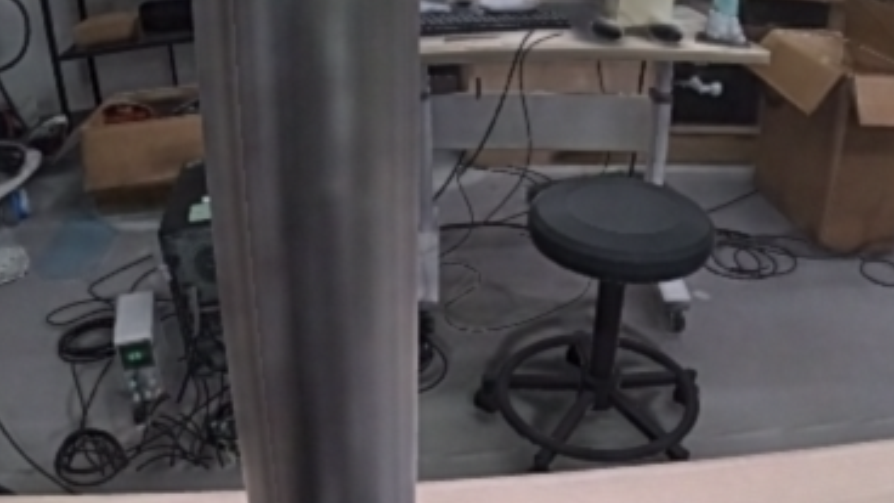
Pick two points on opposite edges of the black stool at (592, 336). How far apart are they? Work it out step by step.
Actual size ~ 47.5 cm
Edge pixels: (580, 461), (609, 177)
Apparent size = sqrt((609 - 580)**2 + (461 - 177)**2) = 285 px
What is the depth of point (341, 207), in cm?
6.2
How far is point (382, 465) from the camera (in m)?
0.077
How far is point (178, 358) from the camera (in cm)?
173.2
